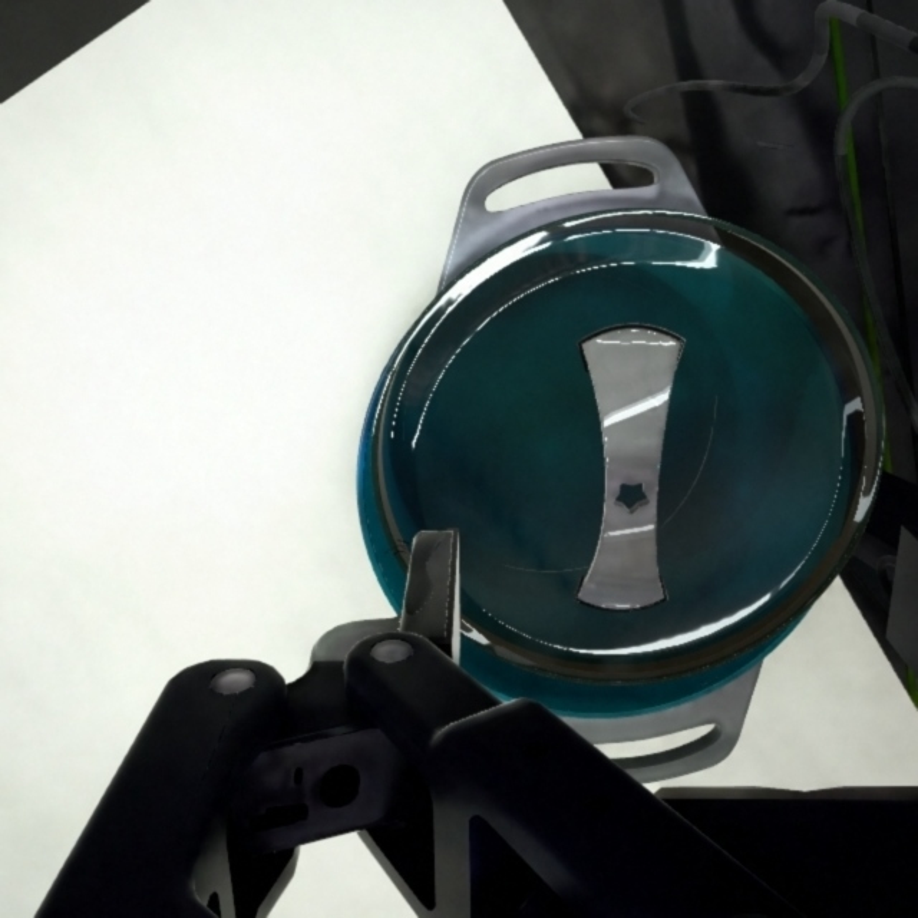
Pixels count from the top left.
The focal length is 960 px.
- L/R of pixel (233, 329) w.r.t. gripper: left
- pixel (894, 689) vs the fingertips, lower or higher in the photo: lower
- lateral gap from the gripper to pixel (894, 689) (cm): right 10.5
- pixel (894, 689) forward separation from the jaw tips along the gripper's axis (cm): 12.0
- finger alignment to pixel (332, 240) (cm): left 7.6, up 3.9
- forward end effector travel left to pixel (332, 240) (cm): 13.1
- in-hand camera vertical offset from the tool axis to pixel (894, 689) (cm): down 10.4
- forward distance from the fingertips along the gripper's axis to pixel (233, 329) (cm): 12.5
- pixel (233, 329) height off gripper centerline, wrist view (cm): up 1.4
